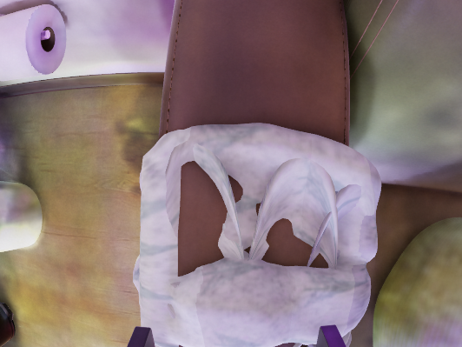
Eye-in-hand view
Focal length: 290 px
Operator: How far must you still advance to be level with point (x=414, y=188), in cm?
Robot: Approximately 28.6 centimetres
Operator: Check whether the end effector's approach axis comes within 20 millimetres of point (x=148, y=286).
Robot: No
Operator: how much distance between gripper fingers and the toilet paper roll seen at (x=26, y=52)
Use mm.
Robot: Approximately 435 millimetres
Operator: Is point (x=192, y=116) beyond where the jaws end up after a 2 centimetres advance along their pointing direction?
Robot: Yes
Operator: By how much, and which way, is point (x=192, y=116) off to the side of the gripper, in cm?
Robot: Left 2.1 centimetres
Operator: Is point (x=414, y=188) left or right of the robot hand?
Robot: Right
